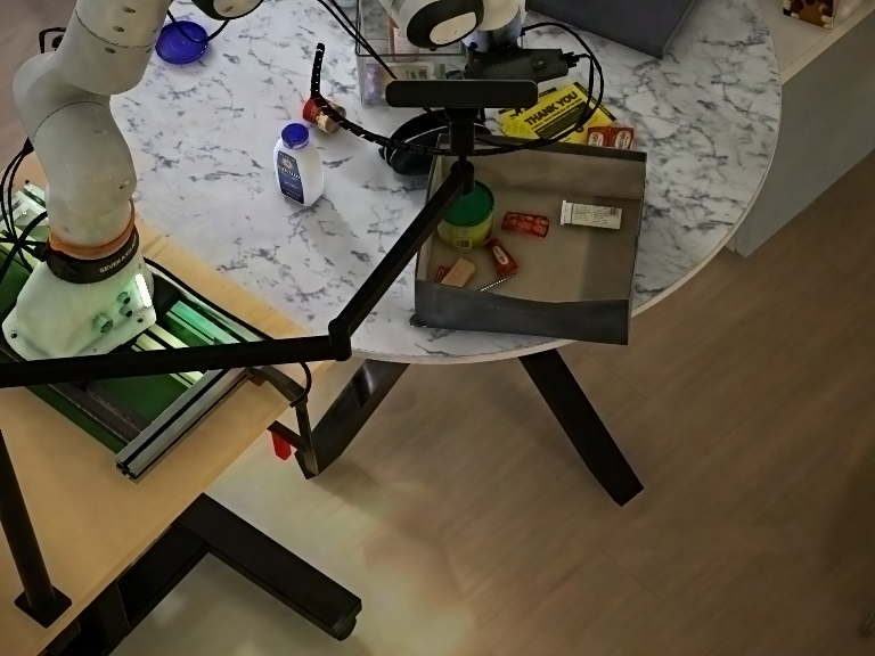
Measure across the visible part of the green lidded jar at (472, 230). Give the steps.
Actual size: about 8.0 cm
Edge pixels: (442, 239), (494, 225)
Size in the image = sqrt((494 - 442)^2 + (239 - 225)^2) = 54 px
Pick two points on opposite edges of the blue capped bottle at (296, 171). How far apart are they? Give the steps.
Actual size: about 7.2 cm
Edge pixels: (275, 171), (323, 171)
Size in the image = 323 - 275 = 48 px
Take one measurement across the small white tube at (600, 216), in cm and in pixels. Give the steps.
Actual size: about 7.4 cm
Edge pixels: (571, 213), (620, 219)
Size in the image = sqrt((620 - 571)^2 + (219 - 213)^2) = 49 px
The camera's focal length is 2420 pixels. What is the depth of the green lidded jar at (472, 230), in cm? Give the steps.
Distance = focal length * actual size / size in the image = 2420 * 8.0 / 54 = 358.5 cm
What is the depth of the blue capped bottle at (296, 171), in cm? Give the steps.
Distance = focal length * actual size / size in the image = 2420 * 7.2 / 48 = 363.0 cm
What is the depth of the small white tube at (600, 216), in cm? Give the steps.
Distance = focal length * actual size / size in the image = 2420 * 7.4 / 49 = 365.5 cm
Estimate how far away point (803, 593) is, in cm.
405.4
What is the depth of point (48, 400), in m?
3.361
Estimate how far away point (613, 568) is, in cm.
409.0
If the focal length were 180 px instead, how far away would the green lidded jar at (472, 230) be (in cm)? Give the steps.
Distance = focal length * actual size / size in the image = 180 * 8.0 / 54 = 26.7 cm
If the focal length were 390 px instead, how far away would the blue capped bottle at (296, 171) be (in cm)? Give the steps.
Distance = focal length * actual size / size in the image = 390 * 7.2 / 48 = 58.5 cm
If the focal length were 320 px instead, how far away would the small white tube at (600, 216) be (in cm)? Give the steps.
Distance = focal length * actual size / size in the image = 320 * 7.4 / 49 = 48.3 cm
